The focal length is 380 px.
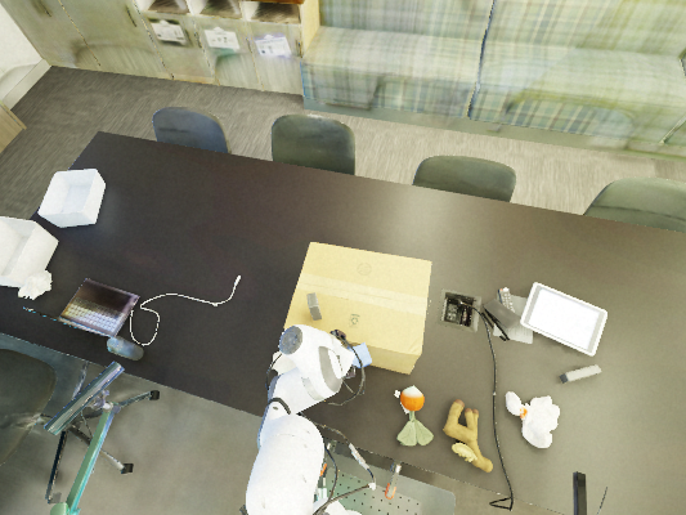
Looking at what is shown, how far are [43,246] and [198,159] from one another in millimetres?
860

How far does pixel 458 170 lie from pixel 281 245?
93.7cm

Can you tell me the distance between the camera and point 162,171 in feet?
6.68

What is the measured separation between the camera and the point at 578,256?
1.70 metres

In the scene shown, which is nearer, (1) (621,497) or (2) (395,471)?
(2) (395,471)

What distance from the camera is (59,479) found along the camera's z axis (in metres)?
1.97

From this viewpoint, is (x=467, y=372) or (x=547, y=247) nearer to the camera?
(x=467, y=372)

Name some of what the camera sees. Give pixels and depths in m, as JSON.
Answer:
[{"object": "tablet", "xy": [556, 322], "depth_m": 1.506}, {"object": "white crate", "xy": [22, 240], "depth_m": 1.831}, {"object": "laptop", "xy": [112, 313], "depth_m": 1.626}, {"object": "white tub", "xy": [67, 207], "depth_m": 1.916}, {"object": "brown plush toy", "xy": [471, 433], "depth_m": 1.320}]

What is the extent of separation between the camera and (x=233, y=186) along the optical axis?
196.8 centimetres

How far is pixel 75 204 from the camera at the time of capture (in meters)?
1.93

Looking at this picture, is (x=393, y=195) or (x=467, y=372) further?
(x=393, y=195)

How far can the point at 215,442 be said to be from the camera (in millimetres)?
2038

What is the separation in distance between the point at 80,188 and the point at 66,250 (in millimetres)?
380

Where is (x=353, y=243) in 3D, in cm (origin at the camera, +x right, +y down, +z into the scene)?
(4.5, -6.3, 177.0)

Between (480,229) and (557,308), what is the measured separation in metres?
0.47

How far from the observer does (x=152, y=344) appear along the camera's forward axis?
156.6 centimetres

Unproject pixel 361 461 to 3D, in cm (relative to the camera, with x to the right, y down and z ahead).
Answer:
(3.8, 44.8, 84.0)

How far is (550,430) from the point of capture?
52.41 inches
